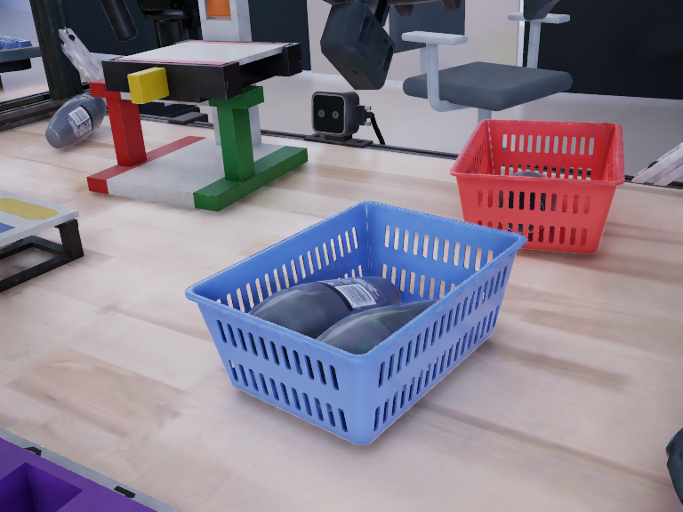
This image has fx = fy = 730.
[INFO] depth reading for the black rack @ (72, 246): 0.542 m.
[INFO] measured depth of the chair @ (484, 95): 2.509 m.
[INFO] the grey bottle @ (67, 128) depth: 0.825 m.
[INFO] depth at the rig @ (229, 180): 0.650 m.
